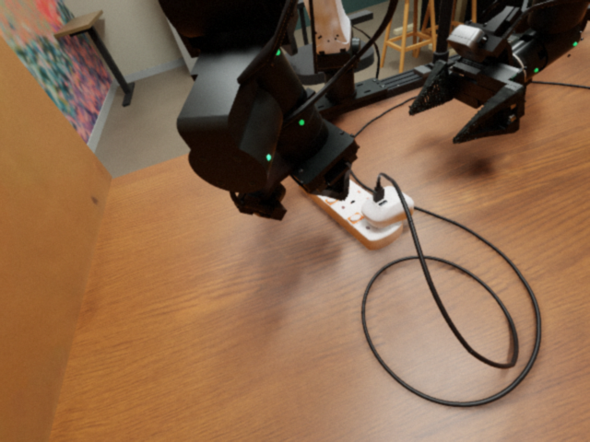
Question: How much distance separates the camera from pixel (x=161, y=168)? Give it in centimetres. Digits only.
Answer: 69.0

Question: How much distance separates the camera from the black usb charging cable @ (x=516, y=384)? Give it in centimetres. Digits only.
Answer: 28.2

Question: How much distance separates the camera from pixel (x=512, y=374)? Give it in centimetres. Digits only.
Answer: 29.6

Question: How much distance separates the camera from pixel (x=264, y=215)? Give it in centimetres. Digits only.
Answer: 33.4

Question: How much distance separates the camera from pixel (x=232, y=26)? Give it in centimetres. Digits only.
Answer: 20.4

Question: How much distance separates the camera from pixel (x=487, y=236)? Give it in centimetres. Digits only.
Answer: 40.6

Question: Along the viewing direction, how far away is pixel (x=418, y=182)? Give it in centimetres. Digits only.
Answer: 49.9

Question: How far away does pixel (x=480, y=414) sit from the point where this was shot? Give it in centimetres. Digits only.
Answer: 28.0

